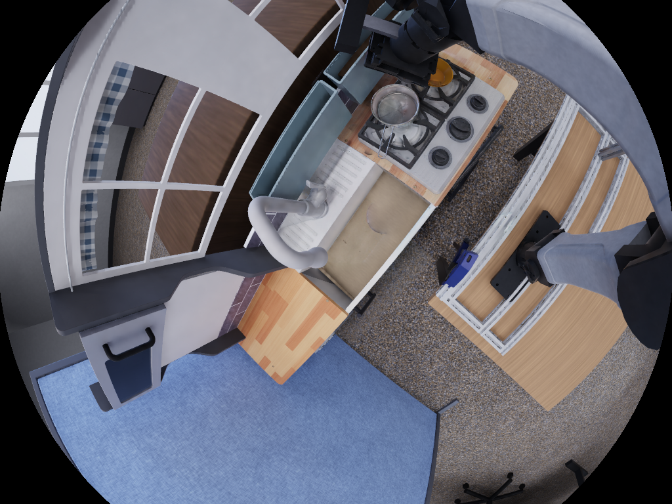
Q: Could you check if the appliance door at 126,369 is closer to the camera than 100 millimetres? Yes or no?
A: No
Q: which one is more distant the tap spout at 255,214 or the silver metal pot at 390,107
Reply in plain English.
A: As for the tap spout at 255,214 and the silver metal pot at 390,107, the farther away is the silver metal pot.
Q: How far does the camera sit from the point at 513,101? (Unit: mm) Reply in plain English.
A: The point at 513,101 sits 678 millimetres from the camera.
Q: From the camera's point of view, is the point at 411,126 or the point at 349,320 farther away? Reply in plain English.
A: Of the point at 349,320 and the point at 411,126, the more remote from the camera is the point at 349,320.
